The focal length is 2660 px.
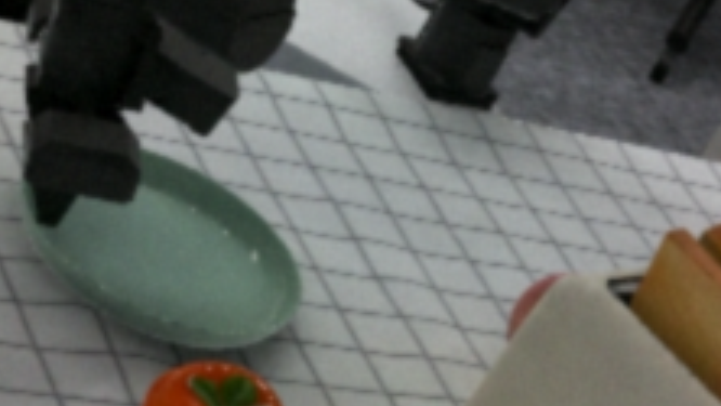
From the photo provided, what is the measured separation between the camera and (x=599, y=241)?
1.89 meters

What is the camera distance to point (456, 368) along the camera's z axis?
1.64m

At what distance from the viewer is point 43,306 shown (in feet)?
4.88

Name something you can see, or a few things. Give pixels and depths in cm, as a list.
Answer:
- light green plate (202, 238): 162.5 cm
- toasted bread slice (703, 293): 142.2 cm

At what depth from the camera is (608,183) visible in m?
1.98

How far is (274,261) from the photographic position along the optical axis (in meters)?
1.63

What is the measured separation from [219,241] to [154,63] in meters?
0.19

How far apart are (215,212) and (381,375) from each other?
15.0 cm

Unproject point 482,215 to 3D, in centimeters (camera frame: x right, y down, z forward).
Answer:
(8.4, 0.9, 183.5)

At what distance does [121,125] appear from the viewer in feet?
4.80

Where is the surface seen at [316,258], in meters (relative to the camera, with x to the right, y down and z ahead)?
(-0.028, 0.035, 1.678)

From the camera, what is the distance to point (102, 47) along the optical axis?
4.812 ft

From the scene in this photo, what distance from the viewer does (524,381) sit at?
4.812 ft

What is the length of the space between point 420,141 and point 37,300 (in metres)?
0.47
